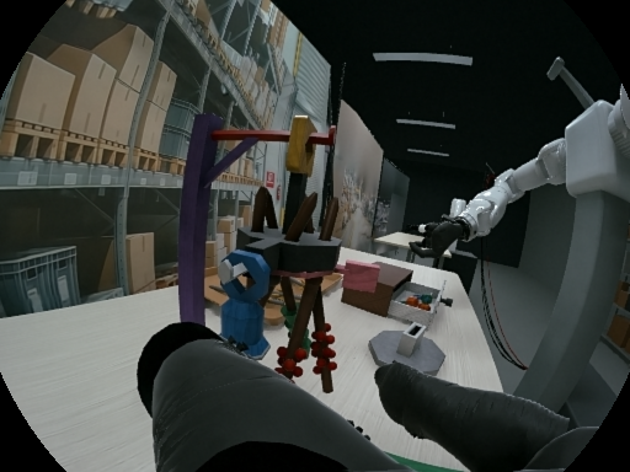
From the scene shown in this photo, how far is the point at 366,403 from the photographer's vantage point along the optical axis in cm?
24.5

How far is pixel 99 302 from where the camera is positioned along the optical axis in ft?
1.027

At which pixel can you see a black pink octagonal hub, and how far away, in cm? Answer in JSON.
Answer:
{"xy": [326, 255], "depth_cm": 15.8}

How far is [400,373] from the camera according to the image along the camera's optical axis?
0.209ft

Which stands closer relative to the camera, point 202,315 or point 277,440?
point 277,440

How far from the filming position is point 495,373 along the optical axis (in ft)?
0.943

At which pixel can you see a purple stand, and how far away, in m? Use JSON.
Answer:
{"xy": [190, 287], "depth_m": 0.200}

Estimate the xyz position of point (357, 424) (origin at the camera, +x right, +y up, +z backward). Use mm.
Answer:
(49, -218, -209)

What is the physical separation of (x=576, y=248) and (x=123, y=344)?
0.880m

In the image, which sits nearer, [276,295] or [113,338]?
[113,338]

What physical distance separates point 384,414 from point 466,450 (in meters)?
0.267

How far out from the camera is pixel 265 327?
1.337 ft

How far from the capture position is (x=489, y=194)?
61.6 centimetres

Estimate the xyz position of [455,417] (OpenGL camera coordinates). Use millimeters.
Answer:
(33, -43, -37)

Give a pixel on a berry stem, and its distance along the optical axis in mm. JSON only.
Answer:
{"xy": [326, 376], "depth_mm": 191}

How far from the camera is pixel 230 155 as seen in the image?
0.607 ft

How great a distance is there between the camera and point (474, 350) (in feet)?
1.210

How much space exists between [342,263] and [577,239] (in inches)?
33.45

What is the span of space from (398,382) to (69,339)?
431 mm

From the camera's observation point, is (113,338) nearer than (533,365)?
Yes
